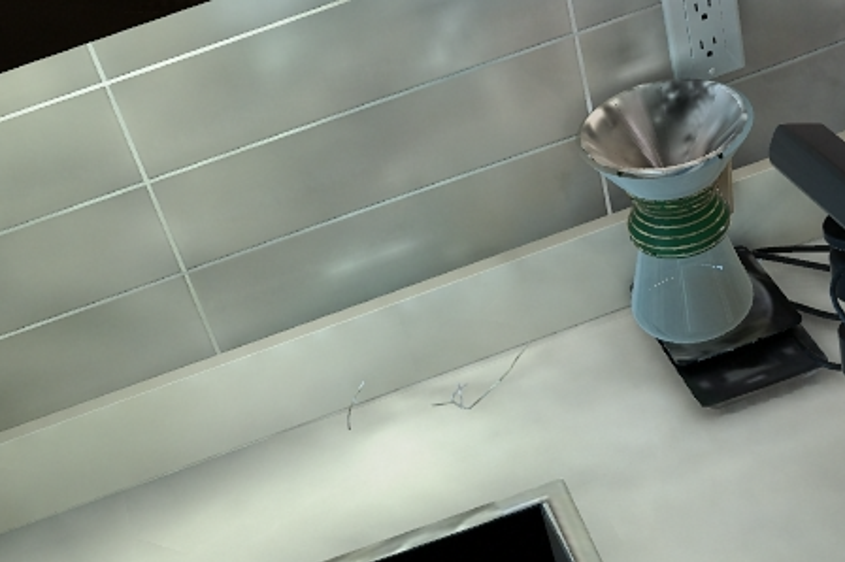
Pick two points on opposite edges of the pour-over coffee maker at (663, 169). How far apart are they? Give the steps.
True size ≈ 24.0 cm
Edges: (663, 79), (663, 338)
Size in the image = 338 − 79 = 259 px
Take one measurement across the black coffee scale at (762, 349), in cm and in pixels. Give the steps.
True size ≈ 13.1 cm
Edges: (681, 377), (792, 303)
Size in the image = √((792 − 681)² + (377 − 303)²) = 133 px
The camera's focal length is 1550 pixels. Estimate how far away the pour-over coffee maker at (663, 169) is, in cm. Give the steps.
Distance = focal length × true size / size in the image = 1550 × 24.0 / 259 = 143.6 cm
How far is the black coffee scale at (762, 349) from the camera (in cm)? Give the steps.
Distance = focal length × true size / size in the image = 1550 × 13.1 / 133 = 152.7 cm
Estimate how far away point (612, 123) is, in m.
1.402
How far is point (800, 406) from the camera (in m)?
1.401
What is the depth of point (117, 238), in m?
1.396
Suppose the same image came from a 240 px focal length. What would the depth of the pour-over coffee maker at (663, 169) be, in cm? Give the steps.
Distance = focal length × true size / size in the image = 240 × 24.0 / 259 = 22.2 cm
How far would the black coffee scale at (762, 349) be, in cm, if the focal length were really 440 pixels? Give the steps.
Distance = focal length × true size / size in the image = 440 × 13.1 / 133 = 43.3 cm
